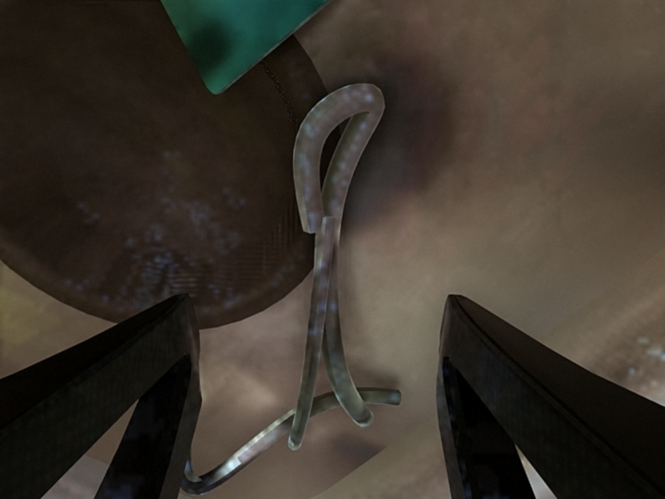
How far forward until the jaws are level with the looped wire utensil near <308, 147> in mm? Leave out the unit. 19
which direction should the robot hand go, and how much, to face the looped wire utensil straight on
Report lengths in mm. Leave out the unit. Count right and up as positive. -1, 30
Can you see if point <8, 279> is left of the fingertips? yes
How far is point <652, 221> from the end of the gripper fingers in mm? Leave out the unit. 95
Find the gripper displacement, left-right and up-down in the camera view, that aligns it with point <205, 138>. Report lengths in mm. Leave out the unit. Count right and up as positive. -32, 22
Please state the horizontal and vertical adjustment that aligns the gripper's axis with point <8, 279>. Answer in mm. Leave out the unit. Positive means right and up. -89, -13
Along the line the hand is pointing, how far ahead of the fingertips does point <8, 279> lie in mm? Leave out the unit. 34
